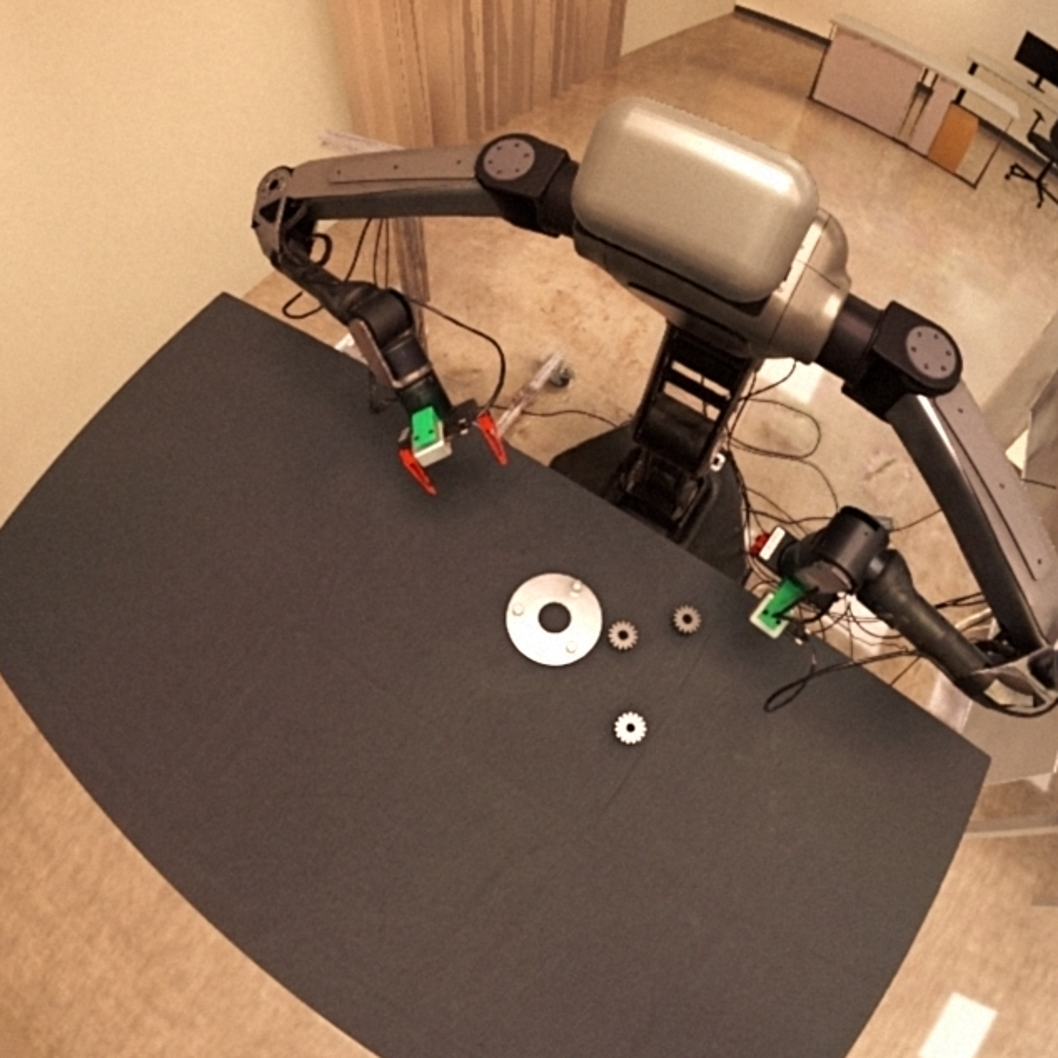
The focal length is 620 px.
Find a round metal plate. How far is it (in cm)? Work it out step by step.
Pixel: (539, 591)
Edge pixels: (507, 619), (600, 619)
Apparent size = 600 - 507 = 93 px
Real size ≈ 13.6 cm
Depth = focal length × real size / apparent size = 620 × 13.6 / 93 = 90.7 cm
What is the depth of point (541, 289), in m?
2.387
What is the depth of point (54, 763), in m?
1.598
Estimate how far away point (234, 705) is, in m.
0.843
